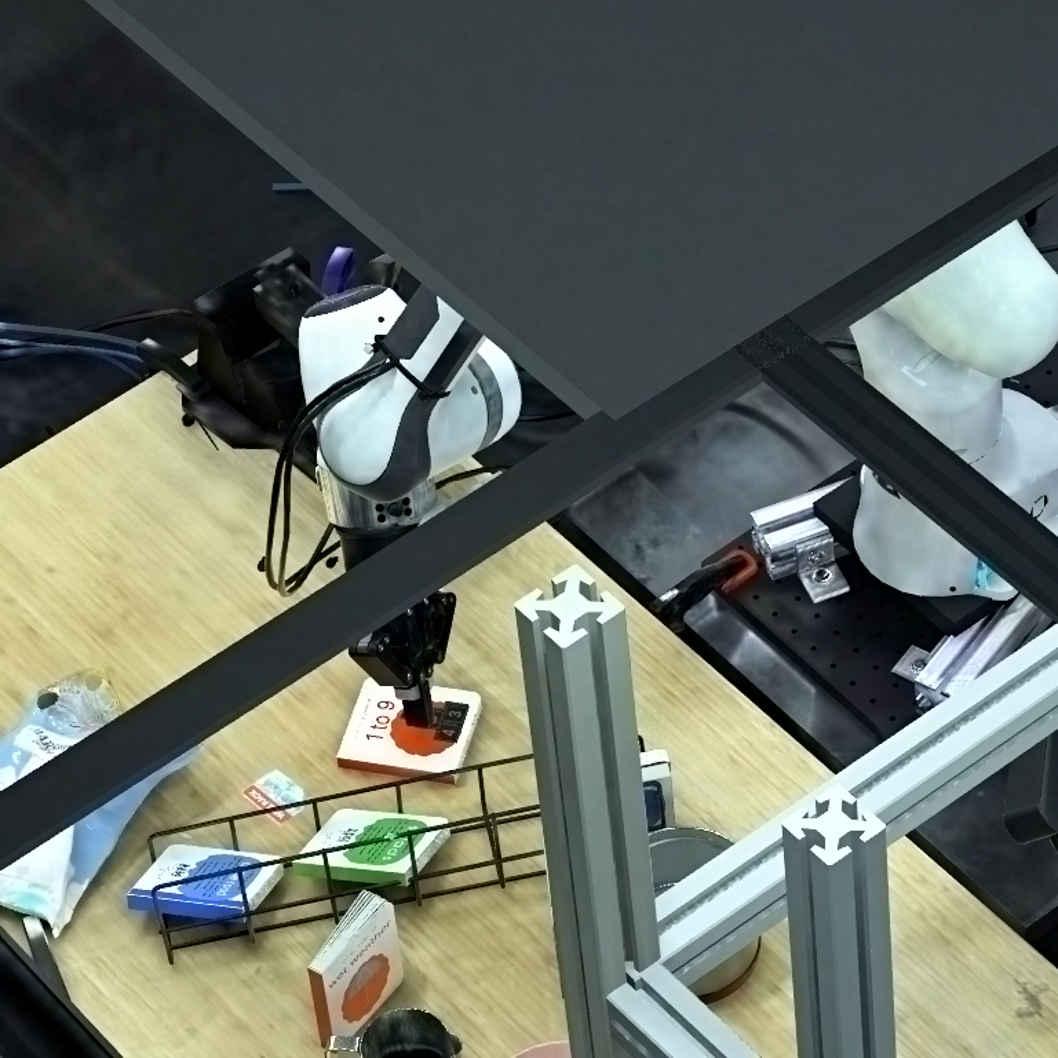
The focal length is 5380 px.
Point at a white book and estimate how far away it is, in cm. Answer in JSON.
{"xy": [338, 984], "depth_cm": 412.5}
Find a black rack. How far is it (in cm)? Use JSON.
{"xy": [387, 838], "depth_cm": 417.2}
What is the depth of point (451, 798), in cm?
433.9
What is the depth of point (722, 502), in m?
4.602
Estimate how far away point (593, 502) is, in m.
4.610
